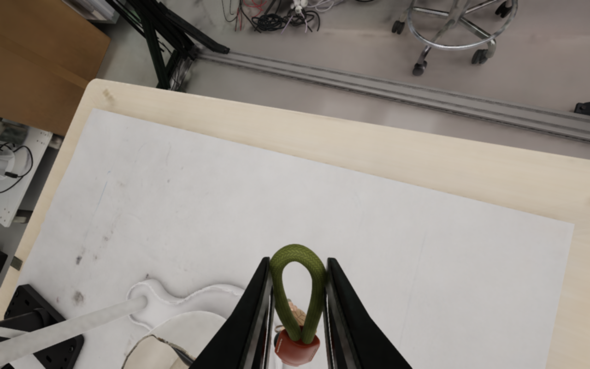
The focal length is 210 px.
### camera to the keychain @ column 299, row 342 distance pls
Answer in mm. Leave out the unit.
120

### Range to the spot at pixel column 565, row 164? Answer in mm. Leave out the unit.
237

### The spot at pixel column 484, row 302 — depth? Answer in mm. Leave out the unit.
220

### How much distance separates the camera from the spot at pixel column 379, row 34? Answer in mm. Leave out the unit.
989

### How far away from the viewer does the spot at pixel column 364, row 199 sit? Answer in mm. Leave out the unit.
269

